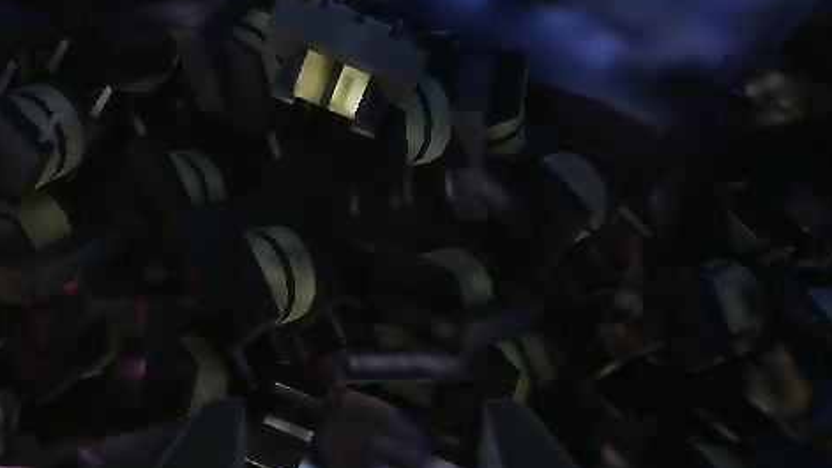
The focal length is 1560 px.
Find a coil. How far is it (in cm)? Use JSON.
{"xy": [363, 78], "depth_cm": 14.9}
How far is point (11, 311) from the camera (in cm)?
15.9
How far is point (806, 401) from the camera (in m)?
0.152
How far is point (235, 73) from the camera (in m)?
0.167
